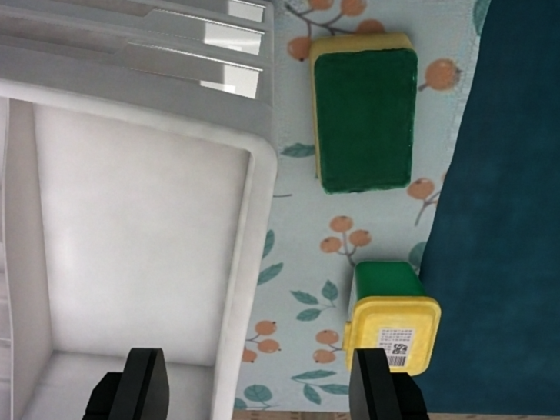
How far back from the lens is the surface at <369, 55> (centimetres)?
Around 34.7cm.
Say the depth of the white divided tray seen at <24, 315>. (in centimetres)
About 21.4cm.
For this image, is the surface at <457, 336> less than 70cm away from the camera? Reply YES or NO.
YES
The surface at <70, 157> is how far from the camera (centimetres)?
Its depth is about 20.3cm.
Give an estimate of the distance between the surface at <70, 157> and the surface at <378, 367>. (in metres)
Approximately 0.146m.
